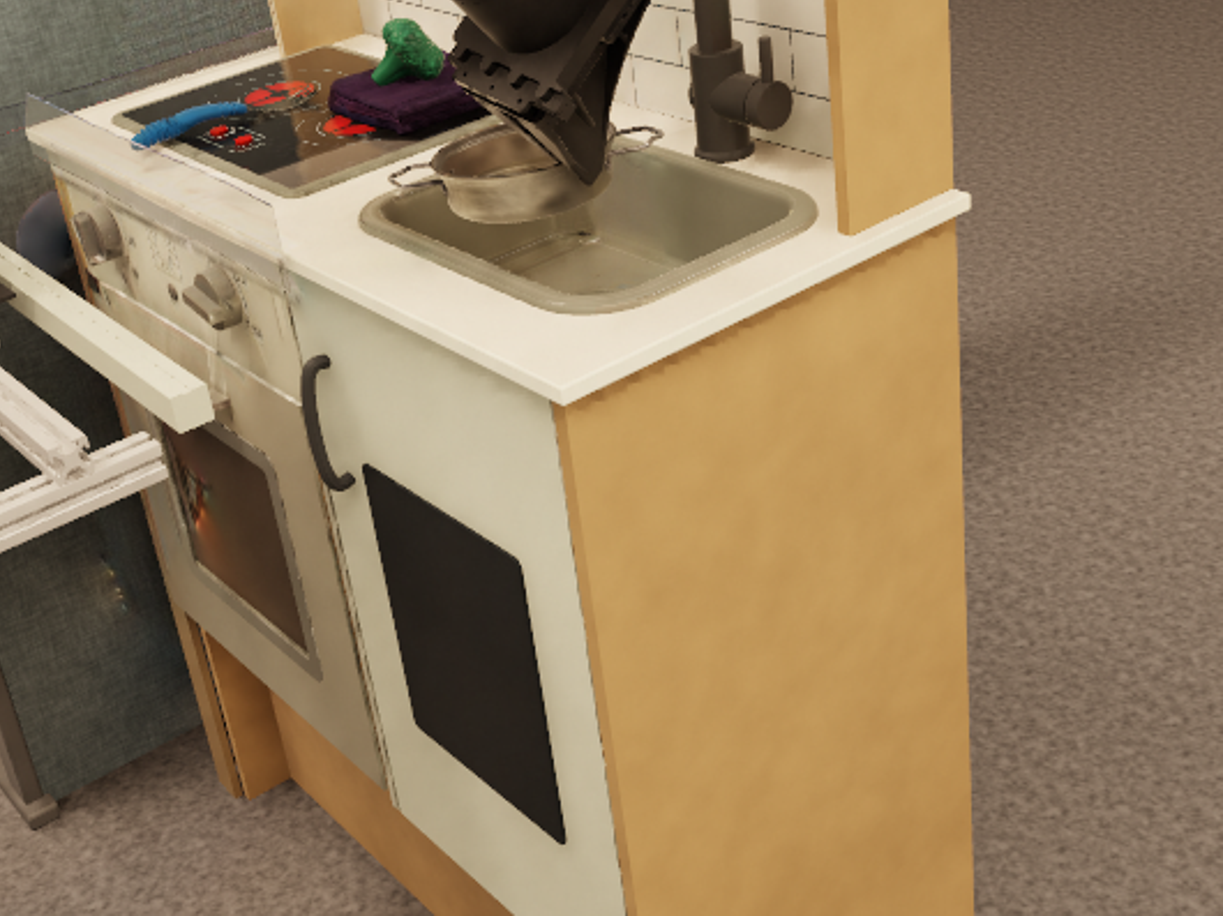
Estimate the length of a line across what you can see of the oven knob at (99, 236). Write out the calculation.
Actual size ~ 4.0 cm
Edges: (87, 209), (110, 260)
Size in pixels = sqrt((110 - 87)**2 + (260 - 209)**2) = 56 px
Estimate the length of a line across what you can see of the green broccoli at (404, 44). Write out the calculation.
Actual size ~ 3.9 cm
Edges: (401, 18), (409, 75)
Size in pixels = sqrt((409 - 401)**2 + (75 - 18)**2) = 58 px
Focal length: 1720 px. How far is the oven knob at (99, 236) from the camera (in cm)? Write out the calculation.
Depth = focal length * actual size / size in pixels = 1720 * 4.0 / 56 = 122.9 cm
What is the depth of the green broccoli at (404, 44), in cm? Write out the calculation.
Depth = focal length * actual size / size in pixels = 1720 * 3.9 / 58 = 115.7 cm
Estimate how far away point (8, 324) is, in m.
1.418
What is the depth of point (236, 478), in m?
1.224
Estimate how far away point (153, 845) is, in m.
1.515
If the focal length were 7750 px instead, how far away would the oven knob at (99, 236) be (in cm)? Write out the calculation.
Depth = focal length * actual size / size in pixels = 7750 * 4.0 / 56 = 553.6 cm
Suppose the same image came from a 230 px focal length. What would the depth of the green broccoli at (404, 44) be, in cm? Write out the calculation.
Depth = focal length * actual size / size in pixels = 230 * 3.9 / 58 = 15.5 cm
